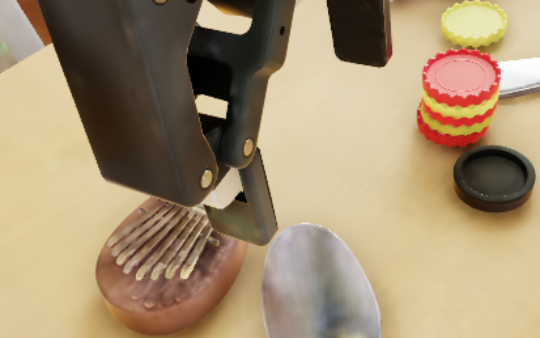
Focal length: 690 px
* **real distance the spot at (183, 231) to the red chip at pixel (451, 142) (millimeters):** 122
* **real distance the silver spoon at pixel (302, 324) to the yellow chip at pixel (480, 30) (millimeters):** 185
* **real distance the spot at (215, 112) to the spot at (107, 150) (millimeters):** 185
* **real distance the spot at (132, 85) to the spot at (518, 216) (millimeters):** 186
* **real distance the spot at (186, 17) to the spot at (381, 307) (millimeters):** 151
* **the silver spoon at pixel (302, 324)-the yellow chip at pixel (480, 30) closer to camera:** silver spoon
* **larger camera distance the red chip at pixel (451, 142) or the spot at (186, 17):** red chip at pixel (451, 142)
